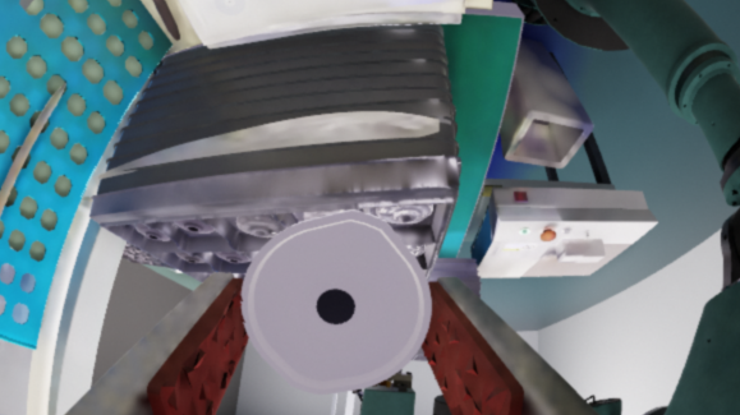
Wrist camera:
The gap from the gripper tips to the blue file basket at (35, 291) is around 22.1 centimeters.
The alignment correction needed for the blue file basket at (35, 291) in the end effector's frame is 20.5 centimeters to the left and 4.0 centimeters down.
